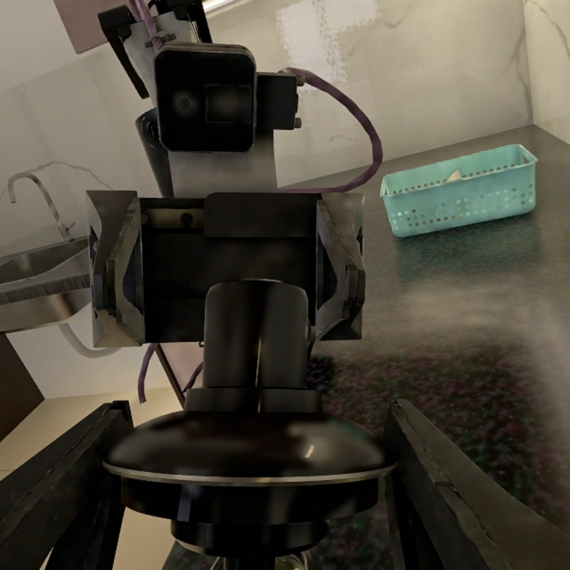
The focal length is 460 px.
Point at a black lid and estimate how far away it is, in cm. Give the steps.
Position in the image: (253, 419)
Endpoints: (195, 387), (376, 503)
Span in the image = sqrt((376 - 195)^2 + (503 - 387)^2) = 215 px
Actual span: about 3.8 cm
Distance = focal length * actual span / span in the image = 460 * 3.8 / 215 = 8.1 cm
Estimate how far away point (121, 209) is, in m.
0.171
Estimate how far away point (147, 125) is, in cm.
27.3
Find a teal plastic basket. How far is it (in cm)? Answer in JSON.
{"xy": [477, 198], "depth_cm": 79.6}
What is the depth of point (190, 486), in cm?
6.9
